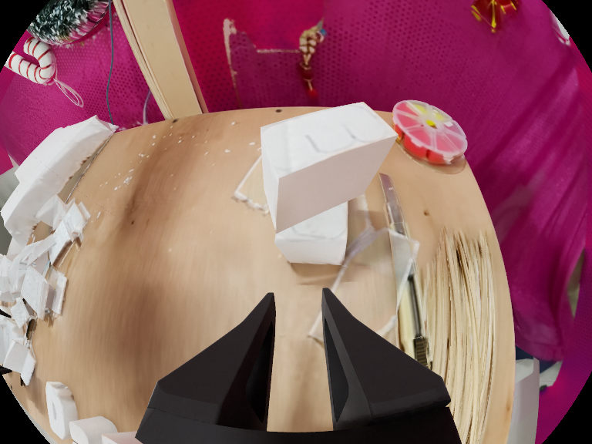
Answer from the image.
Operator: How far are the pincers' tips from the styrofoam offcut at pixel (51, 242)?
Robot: 13.6in
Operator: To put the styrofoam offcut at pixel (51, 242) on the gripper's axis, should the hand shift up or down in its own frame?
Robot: down
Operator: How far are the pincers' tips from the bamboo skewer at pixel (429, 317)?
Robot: 4.9in
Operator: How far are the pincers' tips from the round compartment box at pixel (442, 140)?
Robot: 9.7in
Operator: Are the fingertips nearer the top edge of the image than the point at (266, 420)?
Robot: yes
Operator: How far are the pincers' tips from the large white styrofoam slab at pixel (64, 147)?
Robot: 15.9in
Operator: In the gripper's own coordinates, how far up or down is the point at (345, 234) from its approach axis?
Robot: up by 0.6in
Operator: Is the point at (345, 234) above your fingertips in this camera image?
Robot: yes
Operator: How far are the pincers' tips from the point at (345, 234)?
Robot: 2.1in
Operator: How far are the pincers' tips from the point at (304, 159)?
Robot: 2.7in
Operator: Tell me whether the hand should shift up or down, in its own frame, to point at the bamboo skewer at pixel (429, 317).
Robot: down
